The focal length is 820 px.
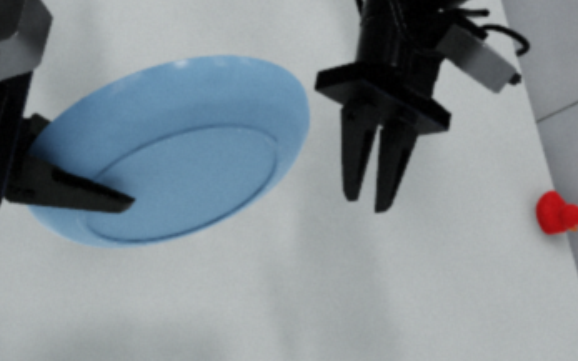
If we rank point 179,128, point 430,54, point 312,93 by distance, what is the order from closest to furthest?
point 179,128, point 430,54, point 312,93

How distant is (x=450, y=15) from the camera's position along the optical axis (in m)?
0.611

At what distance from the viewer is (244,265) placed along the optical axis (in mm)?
746

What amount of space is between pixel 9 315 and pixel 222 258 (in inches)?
7.75

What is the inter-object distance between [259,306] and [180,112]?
1.064 feet

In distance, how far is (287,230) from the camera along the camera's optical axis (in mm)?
783

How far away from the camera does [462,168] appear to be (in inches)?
36.82

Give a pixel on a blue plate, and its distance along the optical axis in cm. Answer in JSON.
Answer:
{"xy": [254, 130], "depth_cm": 49.3}

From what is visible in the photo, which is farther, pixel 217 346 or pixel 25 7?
pixel 217 346

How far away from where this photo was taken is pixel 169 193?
0.525 meters

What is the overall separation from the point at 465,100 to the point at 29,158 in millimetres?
633

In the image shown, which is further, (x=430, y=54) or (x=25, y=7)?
(x=430, y=54)

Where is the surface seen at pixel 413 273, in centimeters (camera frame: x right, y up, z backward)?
(12.7, -9.5, -84.9)

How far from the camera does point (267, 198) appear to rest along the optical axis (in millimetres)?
783

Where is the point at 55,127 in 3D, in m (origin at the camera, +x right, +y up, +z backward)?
(-0.131, 0.030, -0.455)

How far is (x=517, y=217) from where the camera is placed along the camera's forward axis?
95.7 centimetres

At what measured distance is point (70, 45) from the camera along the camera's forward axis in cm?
72.3

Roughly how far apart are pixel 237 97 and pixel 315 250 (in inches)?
13.70
